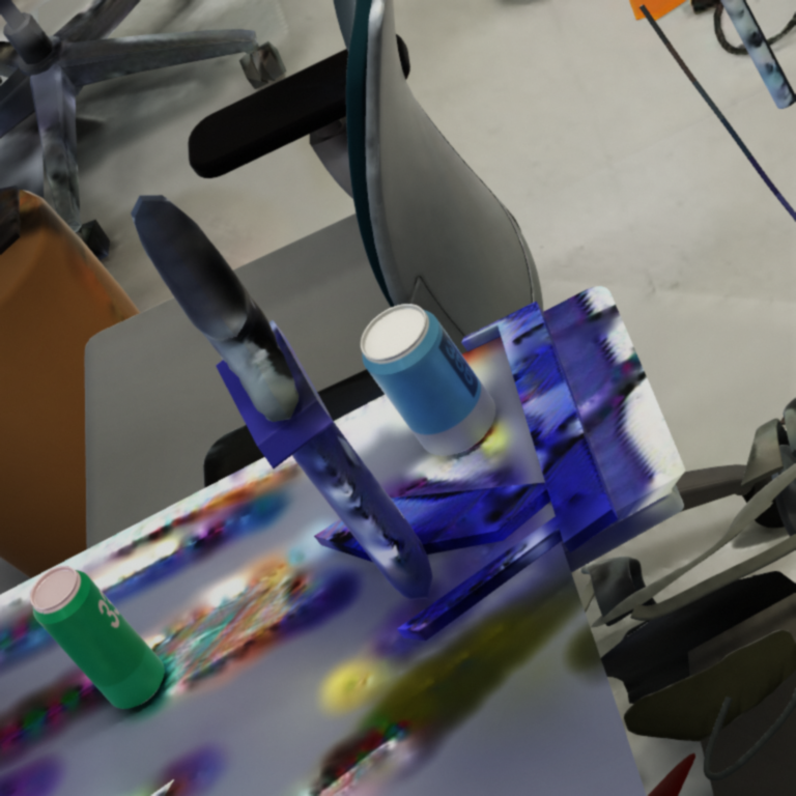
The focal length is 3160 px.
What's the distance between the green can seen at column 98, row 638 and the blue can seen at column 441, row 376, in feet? 1.2
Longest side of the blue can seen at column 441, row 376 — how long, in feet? 0.5
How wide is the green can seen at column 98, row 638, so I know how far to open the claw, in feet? 0.2
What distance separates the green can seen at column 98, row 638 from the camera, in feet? 9.0
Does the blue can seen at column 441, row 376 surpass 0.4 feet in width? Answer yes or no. No.
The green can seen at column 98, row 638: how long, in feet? 0.5
